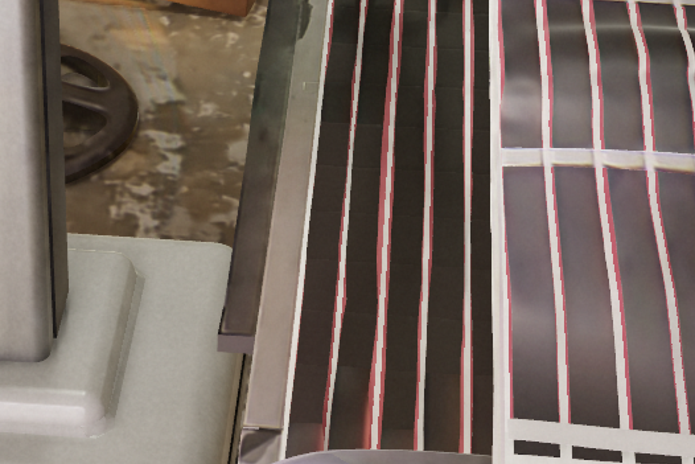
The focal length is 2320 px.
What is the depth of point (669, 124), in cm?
160.0
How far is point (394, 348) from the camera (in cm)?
188.1
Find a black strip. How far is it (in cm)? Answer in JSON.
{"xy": [324, 194], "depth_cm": 205.4}
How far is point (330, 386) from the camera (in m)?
1.839
